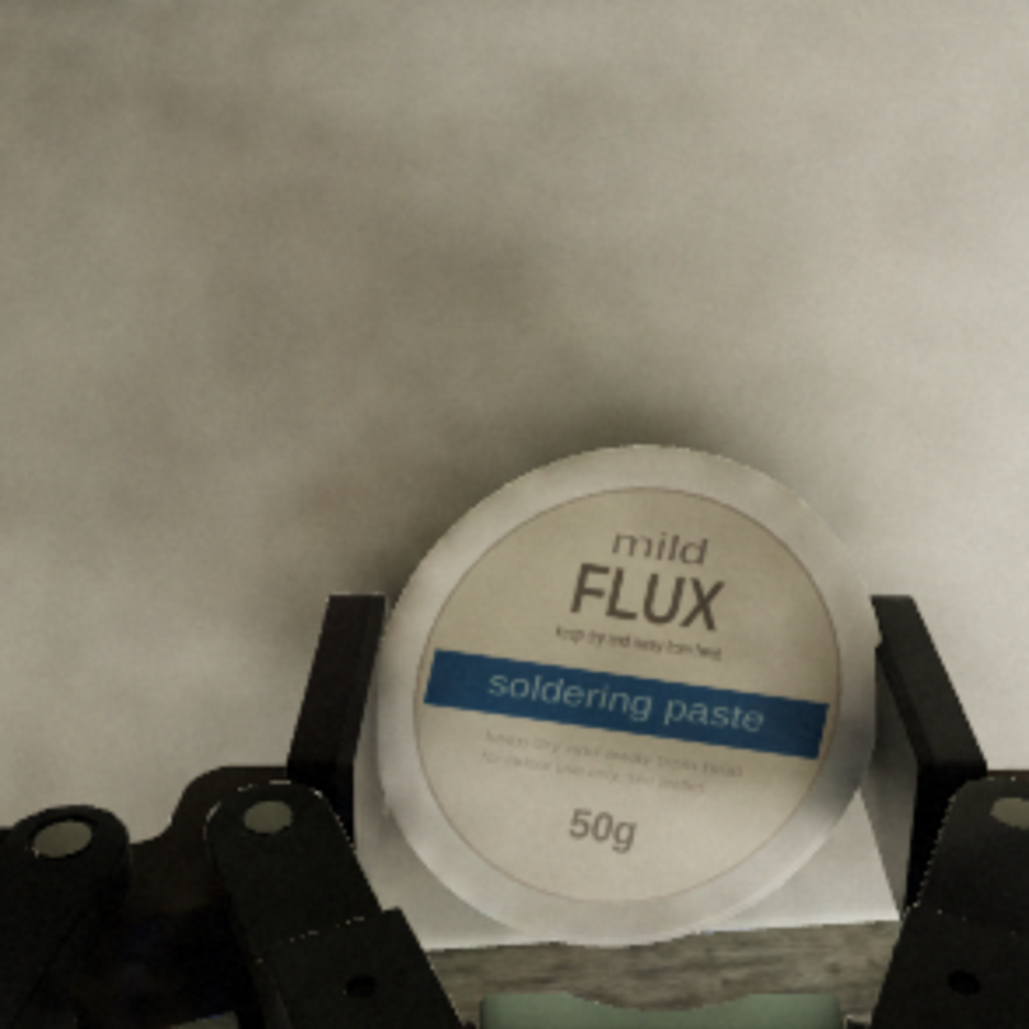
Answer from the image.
| the short white cylinder width (real) | 2.2 inches |
| the short white cylinder depth from viewpoint | 7.0 inches |
